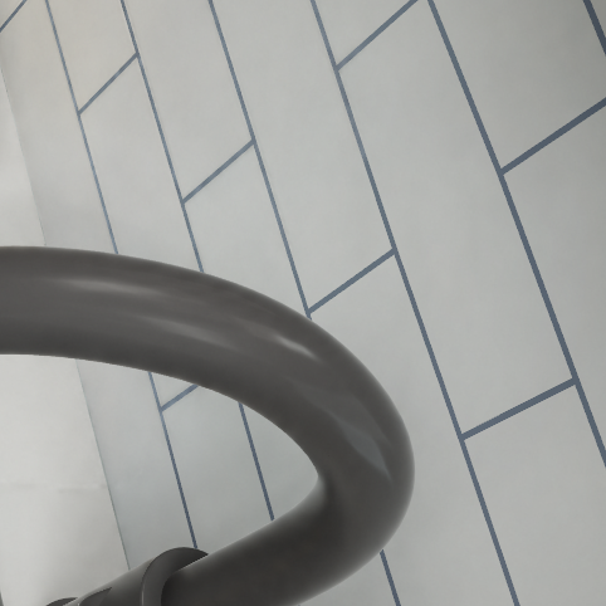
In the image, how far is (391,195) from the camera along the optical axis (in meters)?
0.375

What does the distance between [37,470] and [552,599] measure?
181mm

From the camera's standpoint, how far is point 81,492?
0.469m

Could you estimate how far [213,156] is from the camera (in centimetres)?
42.9

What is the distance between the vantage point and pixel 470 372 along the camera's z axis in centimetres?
35.8

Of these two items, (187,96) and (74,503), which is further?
(74,503)

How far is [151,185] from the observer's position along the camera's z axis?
1.484 ft

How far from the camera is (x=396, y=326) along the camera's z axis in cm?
37.6

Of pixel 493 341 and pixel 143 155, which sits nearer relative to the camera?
pixel 493 341

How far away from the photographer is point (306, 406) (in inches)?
11.29

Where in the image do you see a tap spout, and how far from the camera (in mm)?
(235, 335), 277 mm

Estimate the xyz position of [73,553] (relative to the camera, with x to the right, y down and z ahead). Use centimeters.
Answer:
(-6.9, 7.5, 45.9)

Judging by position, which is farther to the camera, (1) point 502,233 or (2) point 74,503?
(2) point 74,503

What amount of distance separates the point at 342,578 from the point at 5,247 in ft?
0.388

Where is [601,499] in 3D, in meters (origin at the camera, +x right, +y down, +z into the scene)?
(0.062, 0.041, 0.331)

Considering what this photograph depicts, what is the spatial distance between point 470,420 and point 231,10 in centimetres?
13.6

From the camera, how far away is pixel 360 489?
0.310 m

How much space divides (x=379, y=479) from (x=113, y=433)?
180 mm
